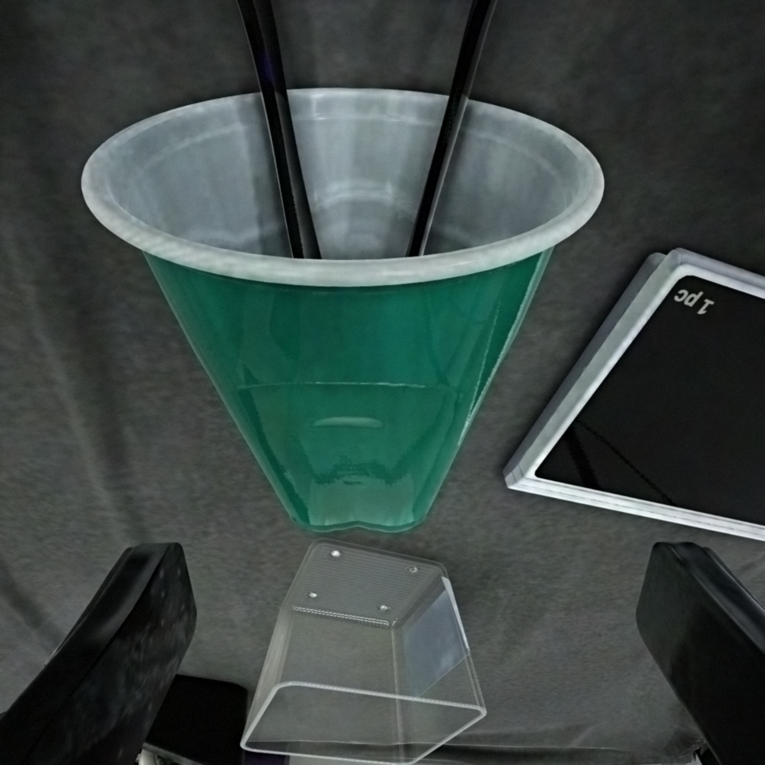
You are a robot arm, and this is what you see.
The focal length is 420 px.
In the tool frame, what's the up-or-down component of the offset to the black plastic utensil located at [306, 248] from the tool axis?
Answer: I'd say 5.6cm up.
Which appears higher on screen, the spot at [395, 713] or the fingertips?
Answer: In the 2D image, the fingertips appear higher than the spot at [395, 713].
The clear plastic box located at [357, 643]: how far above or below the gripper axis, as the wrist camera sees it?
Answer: It's 11.9cm down.
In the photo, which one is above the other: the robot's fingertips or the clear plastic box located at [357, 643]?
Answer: In the photo, the robot's fingertips are above the clear plastic box located at [357, 643].
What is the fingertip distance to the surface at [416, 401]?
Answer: Looks like 2.9cm.
